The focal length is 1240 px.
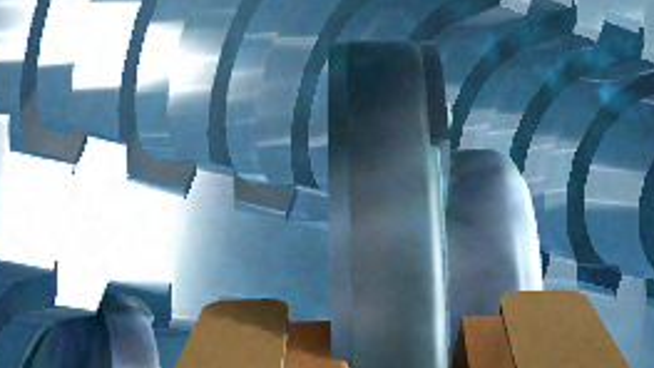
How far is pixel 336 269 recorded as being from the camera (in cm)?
5.8

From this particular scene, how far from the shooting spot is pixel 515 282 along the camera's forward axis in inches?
2.51

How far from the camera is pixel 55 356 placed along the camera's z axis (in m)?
0.138

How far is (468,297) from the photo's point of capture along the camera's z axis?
0.209 ft

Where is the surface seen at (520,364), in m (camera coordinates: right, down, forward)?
(0.009, 0.008, 0.055)

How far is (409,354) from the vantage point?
2.24 inches

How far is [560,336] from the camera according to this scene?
5.7 cm

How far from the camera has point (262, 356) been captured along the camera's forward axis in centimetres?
5.7

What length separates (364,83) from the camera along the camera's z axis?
6.4 centimetres

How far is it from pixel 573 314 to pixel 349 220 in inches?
0.46

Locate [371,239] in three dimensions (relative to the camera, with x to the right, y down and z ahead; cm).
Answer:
(0.2, 0.3, 5.8)

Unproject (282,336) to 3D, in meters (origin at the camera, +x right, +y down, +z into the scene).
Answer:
(-0.002, 0.007, 0.059)

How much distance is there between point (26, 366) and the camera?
0.145m
